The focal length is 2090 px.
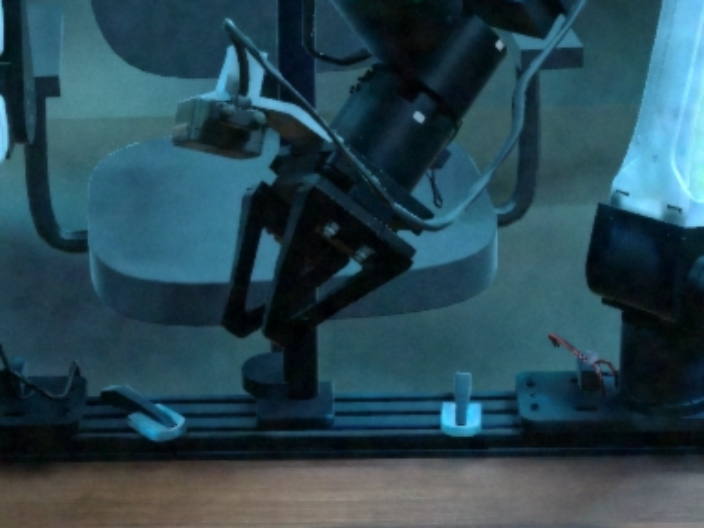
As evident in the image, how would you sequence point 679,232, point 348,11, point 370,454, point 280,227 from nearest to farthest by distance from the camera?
point 348,11, point 280,227, point 679,232, point 370,454

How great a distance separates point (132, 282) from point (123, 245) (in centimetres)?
8.3

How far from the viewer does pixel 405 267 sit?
1073 millimetres

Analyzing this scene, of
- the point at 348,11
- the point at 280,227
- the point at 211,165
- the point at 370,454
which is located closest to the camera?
the point at 348,11

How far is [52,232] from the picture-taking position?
8.217ft

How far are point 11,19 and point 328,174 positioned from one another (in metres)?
0.566

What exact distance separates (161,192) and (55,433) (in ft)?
3.712

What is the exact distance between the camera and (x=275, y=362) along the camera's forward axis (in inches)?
57.87

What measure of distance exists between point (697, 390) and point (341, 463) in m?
0.245

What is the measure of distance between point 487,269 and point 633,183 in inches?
40.68

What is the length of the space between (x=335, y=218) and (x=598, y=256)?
358 millimetres

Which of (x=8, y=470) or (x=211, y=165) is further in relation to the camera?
(x=211, y=165)

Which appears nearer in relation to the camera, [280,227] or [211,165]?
[280,227]

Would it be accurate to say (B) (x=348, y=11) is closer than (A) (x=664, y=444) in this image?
Yes

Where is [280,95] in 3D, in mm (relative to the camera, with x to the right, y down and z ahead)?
(-46, -109, 1352)

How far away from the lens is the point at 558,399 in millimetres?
1437

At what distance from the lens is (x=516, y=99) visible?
1.110 meters

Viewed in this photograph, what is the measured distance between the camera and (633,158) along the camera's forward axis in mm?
1360

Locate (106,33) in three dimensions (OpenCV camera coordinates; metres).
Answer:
(-0.307, -0.288, 2.616)

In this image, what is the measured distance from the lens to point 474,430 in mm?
1416

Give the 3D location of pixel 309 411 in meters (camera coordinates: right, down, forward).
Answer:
(-0.029, 0.101, 1.431)

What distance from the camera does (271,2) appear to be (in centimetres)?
262.8

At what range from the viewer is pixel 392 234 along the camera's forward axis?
3.510 ft
